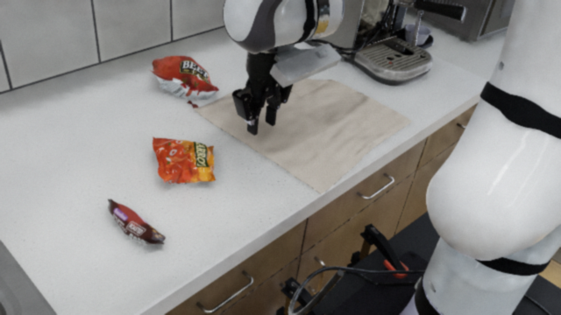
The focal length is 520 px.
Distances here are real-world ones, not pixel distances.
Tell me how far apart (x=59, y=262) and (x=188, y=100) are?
0.477 meters

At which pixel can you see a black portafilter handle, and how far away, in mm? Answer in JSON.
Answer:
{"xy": [436, 9], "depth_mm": 1166}

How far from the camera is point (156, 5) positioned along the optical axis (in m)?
1.230

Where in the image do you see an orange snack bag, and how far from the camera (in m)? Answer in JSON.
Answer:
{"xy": [176, 170], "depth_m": 0.880}

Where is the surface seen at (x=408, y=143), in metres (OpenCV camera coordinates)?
(0.271, -0.031, 1.101)

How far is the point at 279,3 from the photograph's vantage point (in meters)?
0.655

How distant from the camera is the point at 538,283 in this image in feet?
2.980

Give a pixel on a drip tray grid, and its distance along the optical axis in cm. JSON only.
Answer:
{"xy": [379, 51], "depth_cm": 130.5}

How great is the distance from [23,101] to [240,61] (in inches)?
19.57

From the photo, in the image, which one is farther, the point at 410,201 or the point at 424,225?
the point at 410,201

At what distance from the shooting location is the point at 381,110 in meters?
1.160

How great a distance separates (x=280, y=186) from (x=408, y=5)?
0.565 metres

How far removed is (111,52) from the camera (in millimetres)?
1205

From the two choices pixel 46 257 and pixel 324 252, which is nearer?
pixel 46 257

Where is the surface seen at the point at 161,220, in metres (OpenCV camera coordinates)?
(-0.191, 0.101, 0.833)

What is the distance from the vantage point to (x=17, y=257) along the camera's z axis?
0.746m

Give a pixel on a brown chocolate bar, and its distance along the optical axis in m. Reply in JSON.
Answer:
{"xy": [141, 229], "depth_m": 0.778}

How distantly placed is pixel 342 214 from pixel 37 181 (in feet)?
1.978

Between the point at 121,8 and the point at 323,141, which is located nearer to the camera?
the point at 323,141

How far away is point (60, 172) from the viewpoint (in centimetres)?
89.6

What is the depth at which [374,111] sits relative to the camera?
1154mm

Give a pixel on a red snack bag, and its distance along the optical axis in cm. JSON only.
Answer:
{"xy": [188, 75], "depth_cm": 108.6}
